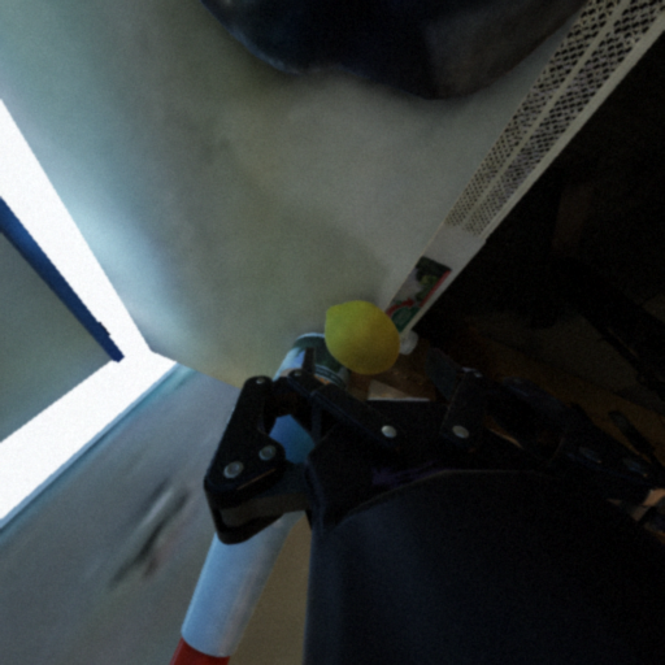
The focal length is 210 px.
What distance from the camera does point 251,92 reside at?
0.422 feet

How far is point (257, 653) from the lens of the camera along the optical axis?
0.687 meters

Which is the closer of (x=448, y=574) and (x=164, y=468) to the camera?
(x=448, y=574)

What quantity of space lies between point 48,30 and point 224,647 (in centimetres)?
39.5

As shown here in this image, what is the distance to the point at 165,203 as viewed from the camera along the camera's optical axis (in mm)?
196

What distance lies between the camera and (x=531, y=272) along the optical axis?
2.732 feet

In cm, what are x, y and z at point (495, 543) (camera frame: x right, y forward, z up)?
(2.3, 2.9, -3.0)

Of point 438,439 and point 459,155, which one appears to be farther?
point 459,155

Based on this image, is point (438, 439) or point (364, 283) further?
point (364, 283)

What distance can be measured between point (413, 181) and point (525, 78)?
59 mm

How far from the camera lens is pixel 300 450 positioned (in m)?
0.164

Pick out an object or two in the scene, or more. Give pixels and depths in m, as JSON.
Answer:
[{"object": "yellow lemon", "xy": [376, 351], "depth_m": 0.169}]

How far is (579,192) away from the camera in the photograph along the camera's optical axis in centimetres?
60.1

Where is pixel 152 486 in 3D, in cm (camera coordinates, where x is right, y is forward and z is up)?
(-27.5, 31.3, -23.5)

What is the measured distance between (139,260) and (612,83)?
0.518 metres

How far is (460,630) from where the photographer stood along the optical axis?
24 mm

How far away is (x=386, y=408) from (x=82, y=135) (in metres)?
0.321

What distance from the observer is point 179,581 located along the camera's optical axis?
0.266m
